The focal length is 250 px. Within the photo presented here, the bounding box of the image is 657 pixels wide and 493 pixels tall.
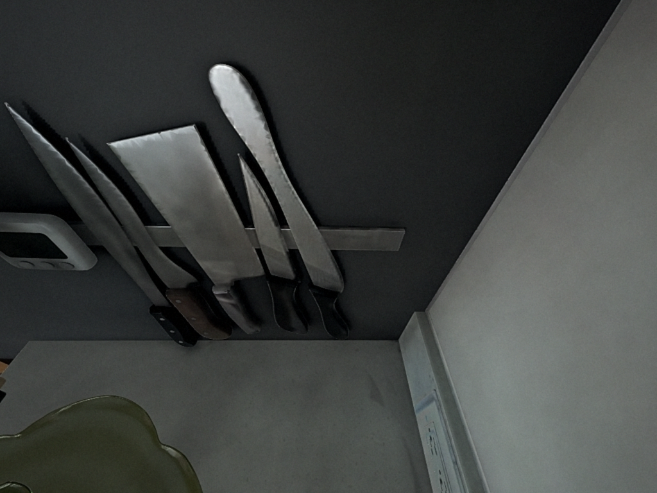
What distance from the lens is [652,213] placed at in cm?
12.8

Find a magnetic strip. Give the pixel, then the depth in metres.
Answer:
(388, 240), 0.258 metres

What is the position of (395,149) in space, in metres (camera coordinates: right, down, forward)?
(0.053, -0.077, 0.197)

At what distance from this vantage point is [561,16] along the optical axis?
14.2 centimetres

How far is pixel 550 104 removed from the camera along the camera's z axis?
176 millimetres

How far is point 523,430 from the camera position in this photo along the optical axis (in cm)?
20.3

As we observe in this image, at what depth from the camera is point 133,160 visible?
189 millimetres

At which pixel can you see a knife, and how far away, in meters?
[264,226], 0.238 meters

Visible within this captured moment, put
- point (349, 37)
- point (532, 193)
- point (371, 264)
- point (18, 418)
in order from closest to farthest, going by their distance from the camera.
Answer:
1. point (349, 37)
2. point (532, 193)
3. point (371, 264)
4. point (18, 418)

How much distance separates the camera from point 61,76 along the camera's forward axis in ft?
0.517

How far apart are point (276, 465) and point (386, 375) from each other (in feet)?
0.640

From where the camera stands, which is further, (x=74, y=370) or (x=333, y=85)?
(x=74, y=370)

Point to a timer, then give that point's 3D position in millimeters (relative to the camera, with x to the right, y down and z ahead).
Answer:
[45, 233], at (-246, -11, 216)

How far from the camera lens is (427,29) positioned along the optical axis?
0.477 feet

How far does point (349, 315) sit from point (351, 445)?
17.1 centimetres

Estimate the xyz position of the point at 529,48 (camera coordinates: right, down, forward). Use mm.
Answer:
(123, -122, 153)

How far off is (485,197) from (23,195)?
416 millimetres

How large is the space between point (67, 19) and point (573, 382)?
1.245 feet

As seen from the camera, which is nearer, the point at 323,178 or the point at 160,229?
the point at 323,178

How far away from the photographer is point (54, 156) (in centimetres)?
18.6
